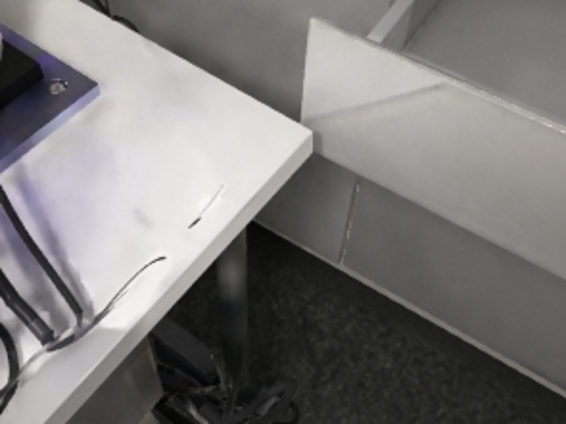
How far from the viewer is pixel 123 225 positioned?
0.513m

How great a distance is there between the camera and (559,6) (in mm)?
736

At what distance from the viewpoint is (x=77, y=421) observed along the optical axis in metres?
0.614

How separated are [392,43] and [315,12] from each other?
183 millimetres

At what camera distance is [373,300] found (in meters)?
1.322

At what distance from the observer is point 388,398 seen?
4.020 ft

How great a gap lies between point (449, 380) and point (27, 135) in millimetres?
932

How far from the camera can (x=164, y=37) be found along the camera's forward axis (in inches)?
39.48

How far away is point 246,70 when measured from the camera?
3.120ft

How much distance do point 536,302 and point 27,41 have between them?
0.754 metres

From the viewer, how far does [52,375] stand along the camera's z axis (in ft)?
1.479

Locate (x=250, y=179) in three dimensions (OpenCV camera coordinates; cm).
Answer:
(-2.6, -2.7, 53.9)

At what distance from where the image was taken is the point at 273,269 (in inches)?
53.13

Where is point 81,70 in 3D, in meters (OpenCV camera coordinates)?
(-0.181, -0.128, 0.602)

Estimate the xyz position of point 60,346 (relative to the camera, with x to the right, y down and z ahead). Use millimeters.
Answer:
(-144, 85, 450)
